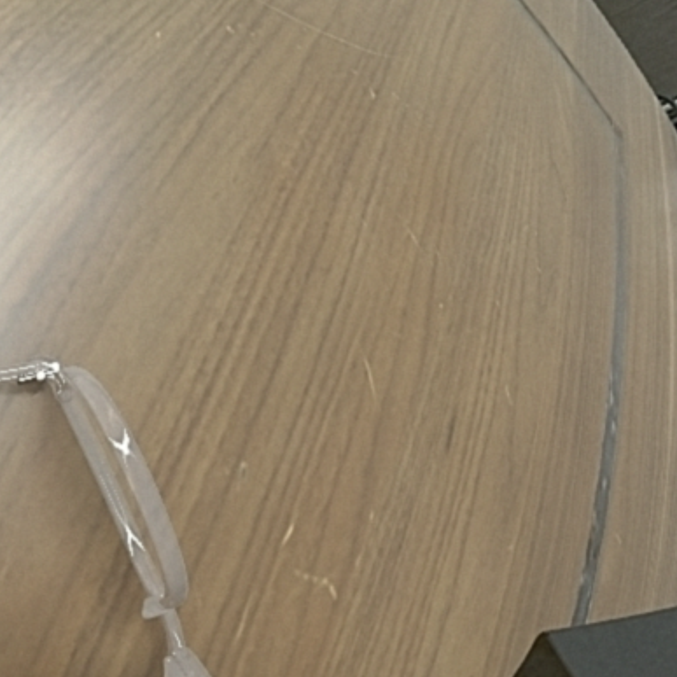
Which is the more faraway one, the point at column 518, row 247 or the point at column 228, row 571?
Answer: The point at column 518, row 247
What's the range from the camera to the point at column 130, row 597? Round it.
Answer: 15 cm
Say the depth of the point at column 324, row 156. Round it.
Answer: 24 cm
